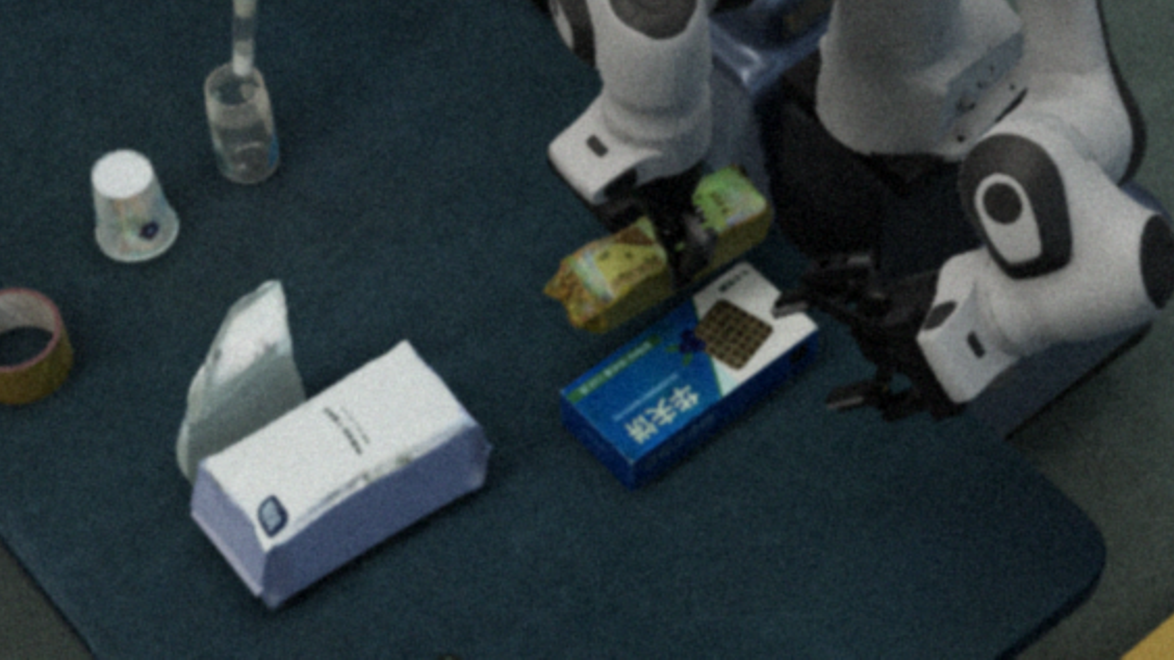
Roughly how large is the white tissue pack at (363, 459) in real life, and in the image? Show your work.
True size ≈ 23.3 cm
Edges: (216, 546), (459, 403)
Size in the image = √((459 − 216)² + (546 − 403)²) = 282 px
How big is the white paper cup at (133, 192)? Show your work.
True size ≈ 9.9 cm
Edges: (131, 152), (139, 260)
Size in the image = √((139 − 131)² + (260 − 152)²) = 108 px
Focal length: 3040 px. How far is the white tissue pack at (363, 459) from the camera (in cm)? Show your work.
Depth = focal length × true size ÷ size in the image = 3040 × 23.3 ÷ 282 = 251.2 cm
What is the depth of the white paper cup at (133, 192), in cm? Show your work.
Depth = focal length × true size ÷ size in the image = 3040 × 9.9 ÷ 108 = 278.7 cm
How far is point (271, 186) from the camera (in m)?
2.795
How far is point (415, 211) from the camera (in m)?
2.774
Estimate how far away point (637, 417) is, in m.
2.580
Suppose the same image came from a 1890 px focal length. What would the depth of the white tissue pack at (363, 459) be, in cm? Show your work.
Depth = focal length × true size ÷ size in the image = 1890 × 23.3 ÷ 282 = 156.2 cm
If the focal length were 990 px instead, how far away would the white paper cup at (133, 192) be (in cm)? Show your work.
Depth = focal length × true size ÷ size in the image = 990 × 9.9 ÷ 108 = 90.8 cm
